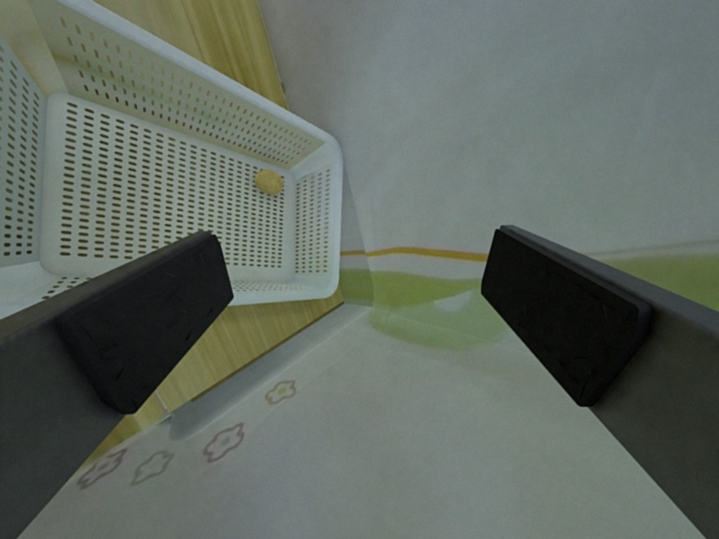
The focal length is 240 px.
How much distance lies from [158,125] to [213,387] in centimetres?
36.8

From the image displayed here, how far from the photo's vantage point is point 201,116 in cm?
30.6

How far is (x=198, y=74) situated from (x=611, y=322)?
37.8cm

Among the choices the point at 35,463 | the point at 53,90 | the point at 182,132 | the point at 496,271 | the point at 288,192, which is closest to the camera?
the point at 35,463

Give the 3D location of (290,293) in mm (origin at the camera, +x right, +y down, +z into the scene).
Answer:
(-97, 34, 337)

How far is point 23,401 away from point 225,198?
386 mm

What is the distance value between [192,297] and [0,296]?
256 mm

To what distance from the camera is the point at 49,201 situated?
247mm

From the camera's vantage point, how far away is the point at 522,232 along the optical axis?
0.068 m

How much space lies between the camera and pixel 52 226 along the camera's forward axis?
24.9 cm

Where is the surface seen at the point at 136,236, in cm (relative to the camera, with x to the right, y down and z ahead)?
(-27.3, -4.0, 29.4)

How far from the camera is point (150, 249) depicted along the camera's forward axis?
0.304m

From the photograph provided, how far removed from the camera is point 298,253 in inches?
17.32

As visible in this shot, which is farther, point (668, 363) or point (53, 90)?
point (53, 90)

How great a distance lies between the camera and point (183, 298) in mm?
61

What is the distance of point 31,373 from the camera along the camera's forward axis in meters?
0.035

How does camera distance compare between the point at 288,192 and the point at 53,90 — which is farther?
the point at 288,192
